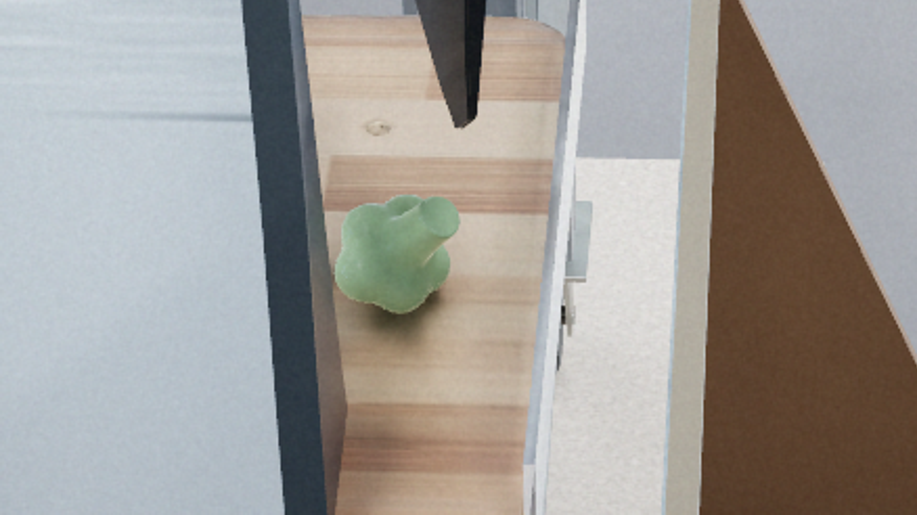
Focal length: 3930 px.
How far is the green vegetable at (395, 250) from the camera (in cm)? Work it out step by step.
True size ≈ 3.2 cm
Edges: (383, 309), (407, 194)
Size in the image = sqrt((407 - 383)^2 + (309 - 194)^2) = 117 px
Depth = focal length * true size / size in the image = 3930 * 3.2 / 117 = 107.5 cm
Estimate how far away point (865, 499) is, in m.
1.329
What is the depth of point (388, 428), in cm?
101.9
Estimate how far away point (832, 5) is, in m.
2.207
